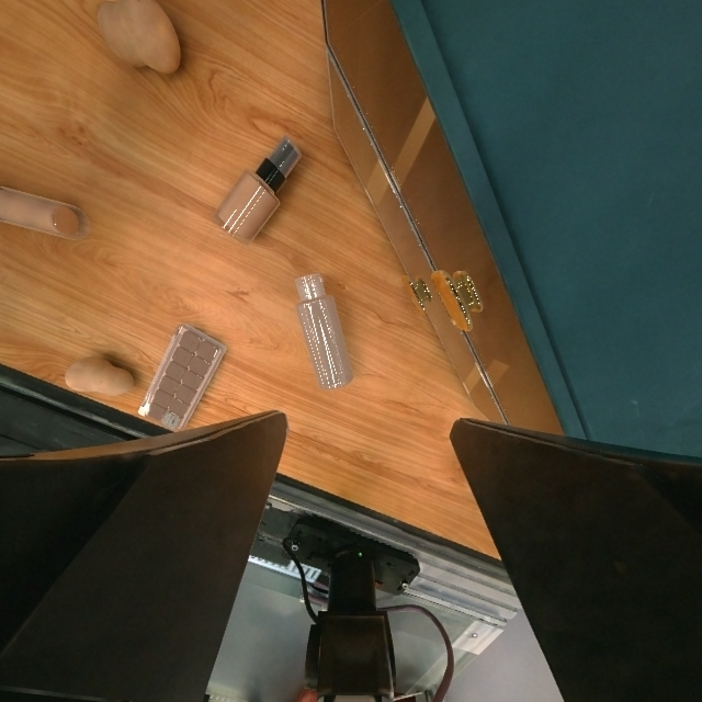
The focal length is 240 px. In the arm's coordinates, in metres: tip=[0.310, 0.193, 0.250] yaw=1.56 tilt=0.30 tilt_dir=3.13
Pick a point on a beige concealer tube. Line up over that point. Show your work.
Beige concealer tube: at (18, 210)
Spot straight below the gripper: (356, 330)
Offset right in the picture ~ -0.301 m
Offset up in the picture ~ 0.114 m
Picture right, in the arm's axes = (cos(yaw), sin(yaw)) = (cos(1.56), sin(1.56)) = (0.011, 1.000)
Picture up, in the arm's axes = (-sin(yaw), cos(yaw)) = (-1.000, 0.011)
Move = offset right * picture right + offset up * picture up = -0.301 * (0.011, 1.000) + 0.114 * (-1.000, 0.011) = (-0.117, -0.300) m
Target = tip + move = (0.310, 0.193) + (-0.117, -0.300) = (0.193, -0.107) m
Distance to move = sqrt((-0.117)**2 + (-0.300)**2) = 0.322 m
Already lined up (within 0.02 m)? 0.322 >= 0.02, so no
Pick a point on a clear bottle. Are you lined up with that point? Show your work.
Clear bottle: at (318, 313)
Spot straight below the gripper: (356, 330)
Offset right in the picture ~ -0.037 m
Offset up in the picture ~ 0.025 m
Picture right, in the arm's axes = (cos(yaw), sin(yaw)) = (cos(1.56), sin(1.56)) = (0.011, 1.000)
Picture up, in the arm's axes = (-sin(yaw), cos(yaw)) = (-1.000, 0.011)
Move = offset right * picture right + offset up * picture up = -0.037 * (0.011, 1.000) + 0.025 * (-1.000, 0.011) = (-0.025, -0.037) m
Target = tip + move = (0.310, 0.193) + (-0.025, -0.037) = (0.285, 0.156) m
Distance to move = sqrt((-0.025)**2 + (-0.037)**2) = 0.045 m
Lined up (within 0.02 m)? 0.045 >= 0.02, so no
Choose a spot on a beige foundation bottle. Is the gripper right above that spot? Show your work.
Beige foundation bottle: at (242, 208)
Spot straight below the gripper: (356, 330)
Offset right in the picture ~ -0.100 m
Offset up in the picture ~ 0.114 m
Picture right, in the arm's axes = (cos(yaw), sin(yaw)) = (cos(1.56), sin(1.56)) = (0.011, 1.000)
Picture up, in the arm's axes = (-sin(yaw), cos(yaw)) = (-1.000, 0.011)
Move = offset right * picture right + offset up * picture up = -0.100 * (0.011, 1.000) + 0.114 * (-1.000, 0.011) = (-0.115, -0.099) m
Target = tip + move = (0.310, 0.193) + (-0.115, -0.099) = (0.195, 0.094) m
Distance to move = sqrt((-0.115)**2 + (-0.099)**2) = 0.152 m
Lined up (within 0.02 m)? 0.152 >= 0.02, so no
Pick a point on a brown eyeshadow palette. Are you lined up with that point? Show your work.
Brown eyeshadow palette: at (180, 380)
Spot straight below the gripper: (356, 330)
Offset right in the picture ~ -0.203 m
Offset up in the picture ~ -0.056 m
Picture right, in the arm's axes = (cos(yaw), sin(yaw)) = (cos(1.56), sin(1.56)) = (0.011, 1.000)
Picture up, in the arm's axes = (-sin(yaw), cos(yaw)) = (-1.000, 0.011)
Move = offset right * picture right + offset up * picture up = -0.203 * (0.011, 1.000) + (-0.056) * (-1.000, 0.011) = (0.054, -0.204) m
Target = tip + move = (0.310, 0.193) + (0.054, -0.204) = (0.364, -0.011) m
Distance to move = sqrt(0.054**2 + (-0.204)**2) = 0.211 m
Lined up (within 0.02 m)? 0.211 >= 0.02, so no
